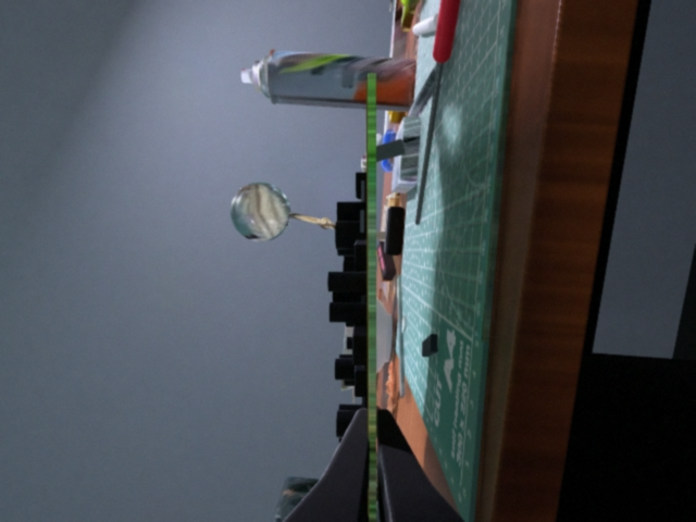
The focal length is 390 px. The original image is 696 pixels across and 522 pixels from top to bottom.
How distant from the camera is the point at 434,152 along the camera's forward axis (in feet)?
0.73

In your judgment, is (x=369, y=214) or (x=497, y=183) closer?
(x=369, y=214)

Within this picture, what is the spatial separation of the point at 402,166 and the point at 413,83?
0.377 feet

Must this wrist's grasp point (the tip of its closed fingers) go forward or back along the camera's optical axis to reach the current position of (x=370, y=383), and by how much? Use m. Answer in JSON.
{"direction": "back", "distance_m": 0.023}

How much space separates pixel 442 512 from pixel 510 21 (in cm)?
12.8

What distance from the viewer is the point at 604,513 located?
0.33 meters

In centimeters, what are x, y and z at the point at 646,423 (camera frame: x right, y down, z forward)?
(37.3, 20.3, 48.4)

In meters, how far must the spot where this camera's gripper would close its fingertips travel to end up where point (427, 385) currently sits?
0.10

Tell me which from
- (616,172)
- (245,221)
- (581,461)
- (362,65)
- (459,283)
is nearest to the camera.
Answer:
(459,283)

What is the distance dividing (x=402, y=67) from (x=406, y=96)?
0.02 meters

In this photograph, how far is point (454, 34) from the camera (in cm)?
18.8

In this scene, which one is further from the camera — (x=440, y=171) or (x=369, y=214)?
(x=440, y=171)

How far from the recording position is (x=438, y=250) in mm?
192

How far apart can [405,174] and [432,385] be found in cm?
15.3

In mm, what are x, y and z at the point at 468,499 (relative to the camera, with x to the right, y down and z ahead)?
(38, 76, 123)

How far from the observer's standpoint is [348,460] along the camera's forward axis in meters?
0.07

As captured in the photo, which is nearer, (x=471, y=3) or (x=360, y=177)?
(x=360, y=177)

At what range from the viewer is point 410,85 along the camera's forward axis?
0.35 m

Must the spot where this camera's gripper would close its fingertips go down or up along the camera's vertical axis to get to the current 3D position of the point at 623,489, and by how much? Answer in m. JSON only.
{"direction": "down", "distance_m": 0.169}

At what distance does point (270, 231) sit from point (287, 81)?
0.14 metres

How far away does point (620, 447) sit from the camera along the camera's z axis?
0.43m

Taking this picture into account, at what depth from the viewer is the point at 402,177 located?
0.916 feet

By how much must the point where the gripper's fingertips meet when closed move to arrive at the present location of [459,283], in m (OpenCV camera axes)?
(0.036, -0.036, 0.046)

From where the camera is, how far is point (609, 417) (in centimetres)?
49.4

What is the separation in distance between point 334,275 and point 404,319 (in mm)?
189

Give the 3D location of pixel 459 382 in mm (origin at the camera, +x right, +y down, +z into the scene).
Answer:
(41, 44, 141)

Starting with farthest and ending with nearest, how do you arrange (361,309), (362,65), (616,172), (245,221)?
1. (616,172)
2. (245,221)
3. (362,65)
4. (361,309)
